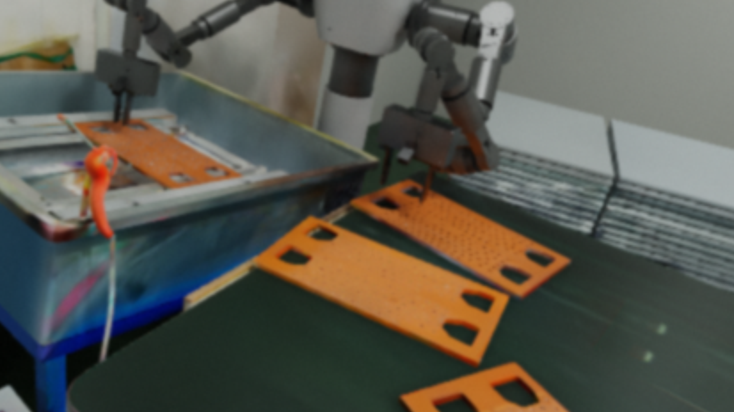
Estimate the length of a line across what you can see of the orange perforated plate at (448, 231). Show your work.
True span ≈ 44.2 cm
Endpoints: (371, 193), (545, 280)
Span in pixels = √((545 − 371)² + (280 − 193)²) = 195 px
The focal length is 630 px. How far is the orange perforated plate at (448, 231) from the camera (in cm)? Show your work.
Depth = focal length × true span ÷ span in pixels = 630 × 44.2 ÷ 195 = 142.8 cm
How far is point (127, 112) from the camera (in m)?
1.699
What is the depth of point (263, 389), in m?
0.935
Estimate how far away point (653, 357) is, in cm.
114.6
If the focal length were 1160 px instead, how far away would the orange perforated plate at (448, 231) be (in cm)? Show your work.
Depth = focal length × true span ÷ span in pixels = 1160 × 44.2 ÷ 195 = 262.9 cm
